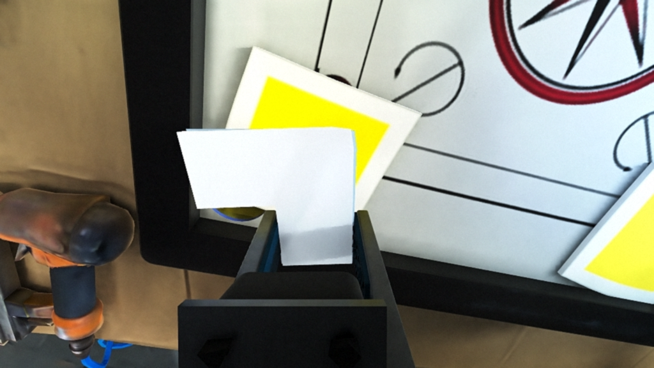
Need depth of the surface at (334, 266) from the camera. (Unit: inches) 8.1in from the camera.
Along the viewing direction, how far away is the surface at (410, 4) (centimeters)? It's 14.9cm away.
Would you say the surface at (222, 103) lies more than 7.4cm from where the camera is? yes
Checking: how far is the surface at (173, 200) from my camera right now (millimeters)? I'd say 180mm.
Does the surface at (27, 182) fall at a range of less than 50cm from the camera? yes
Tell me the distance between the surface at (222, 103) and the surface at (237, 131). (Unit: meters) It comes to 0.066m.
